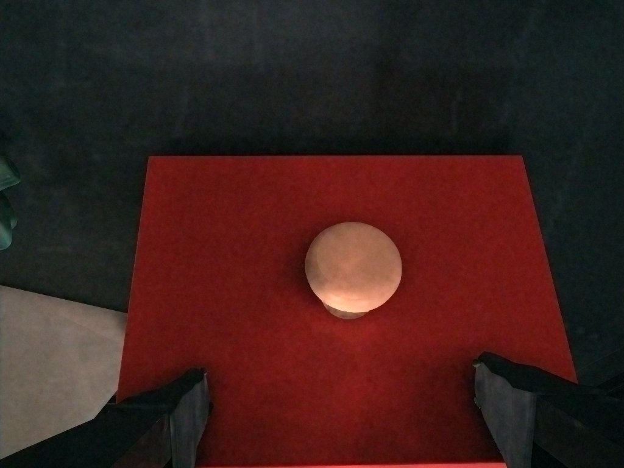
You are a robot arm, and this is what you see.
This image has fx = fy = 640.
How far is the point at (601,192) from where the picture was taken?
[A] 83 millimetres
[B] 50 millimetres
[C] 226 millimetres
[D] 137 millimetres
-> [C] 226 millimetres
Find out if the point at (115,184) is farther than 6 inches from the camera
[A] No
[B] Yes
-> [B] Yes
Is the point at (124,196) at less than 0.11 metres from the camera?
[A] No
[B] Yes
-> [A] No
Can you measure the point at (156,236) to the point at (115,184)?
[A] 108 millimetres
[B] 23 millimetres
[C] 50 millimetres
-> [C] 50 millimetres
